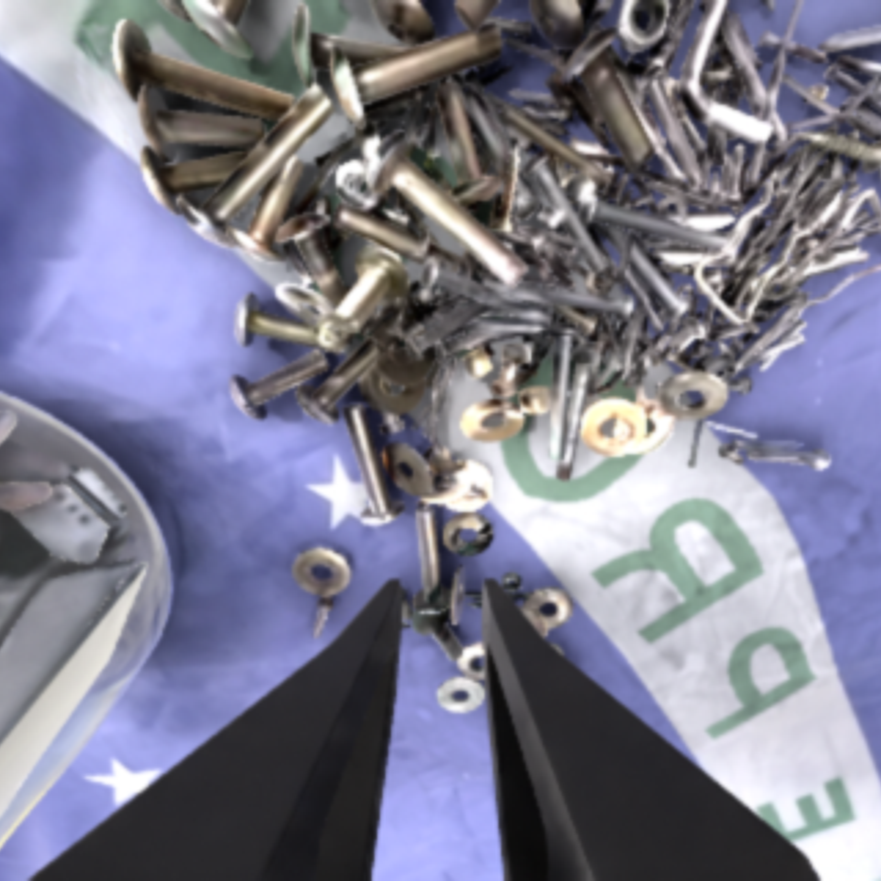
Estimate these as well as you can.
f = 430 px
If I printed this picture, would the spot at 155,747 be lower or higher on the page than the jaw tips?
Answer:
lower
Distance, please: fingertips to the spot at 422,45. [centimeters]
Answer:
11.6 cm
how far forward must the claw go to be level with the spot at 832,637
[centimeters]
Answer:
2.1 cm
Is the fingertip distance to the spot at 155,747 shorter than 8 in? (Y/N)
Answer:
Y
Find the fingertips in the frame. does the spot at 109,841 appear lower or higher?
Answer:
lower
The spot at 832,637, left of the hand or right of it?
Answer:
right
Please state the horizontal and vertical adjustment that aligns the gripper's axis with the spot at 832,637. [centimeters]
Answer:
13.5 cm right; 4.2 cm down
